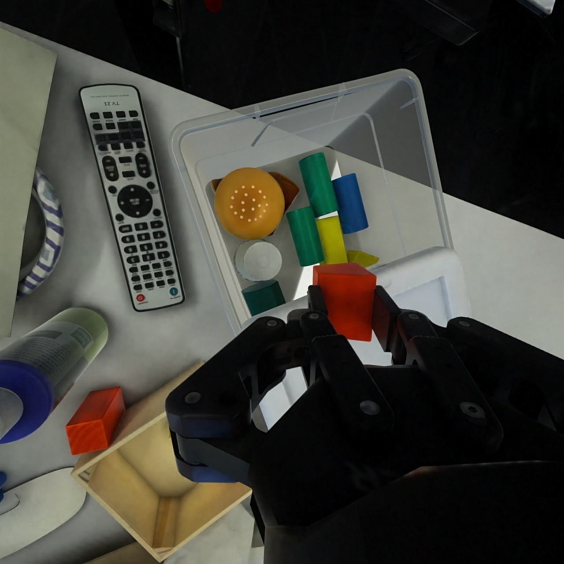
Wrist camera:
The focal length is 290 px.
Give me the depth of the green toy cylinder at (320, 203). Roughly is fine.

12 inches

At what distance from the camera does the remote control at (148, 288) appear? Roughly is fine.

11 inches

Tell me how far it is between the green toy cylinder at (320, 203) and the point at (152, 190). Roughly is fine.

7 inches

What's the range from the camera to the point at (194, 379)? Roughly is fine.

3 inches

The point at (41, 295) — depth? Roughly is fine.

11 inches

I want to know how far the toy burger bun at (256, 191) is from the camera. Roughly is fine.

11 inches

